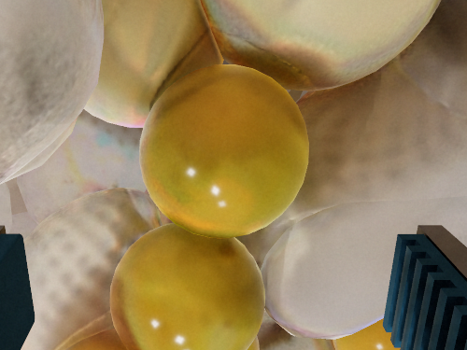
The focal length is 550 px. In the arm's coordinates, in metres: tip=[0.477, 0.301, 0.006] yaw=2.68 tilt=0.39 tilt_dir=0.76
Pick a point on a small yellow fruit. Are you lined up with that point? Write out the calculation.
Small yellow fruit: pixel (222, 147)
Where the gripper would land: (253, 29)
Error right in the image ≈ -0.004 m
Error up in the image ≈ -0.017 m
Image right, in the arm's axes = (cos(yaw), sin(yaw)) = (cos(2.68), sin(2.68)) = (-0.895, 0.445)
Image up, in the arm's axes = (-sin(yaw), cos(yaw)) = (-0.445, -0.895)
Move = error right × image right + error up × image up = -0.004 × (-0.895, 0.445) + (-0.017) × (-0.445, -0.895) = (0.011, 0.013) m
Target = tip + move = (0.477, 0.301) + (0.011, 0.013) = (0.488, 0.314) m
Length of the move = √(0.011² + 0.013²) = 0.017 m
Lined up (within 0.02 m)? 0.017 < 0.02, so yes
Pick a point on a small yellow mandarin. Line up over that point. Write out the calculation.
Small yellow mandarin: pixel (173, 273)
Where the gripper would land: (253, 29)
Error right in the image ≈ -0.015 m
Error up in the image ≈ -0.052 m
Image right, in the arm's axes = (cos(yaw), sin(yaw)) = (cos(2.68), sin(2.68)) = (-0.895, 0.445)
Image up, in the arm's axes = (-sin(yaw), cos(yaw)) = (-0.445, -0.895)
Move = error right × image right + error up × image up = -0.015 × (-0.895, 0.445) + (-0.052) × (-0.445, -0.895) = (0.037, 0.040) m
Target = tip + move = (0.477, 0.301) + (0.037, 0.040) = (0.514, 0.341) m
Length of the move = √(0.037² + 0.040²) = 0.054 m
Already lined up (within 0.02 m)? 0.054 ≥ 0.02, so no
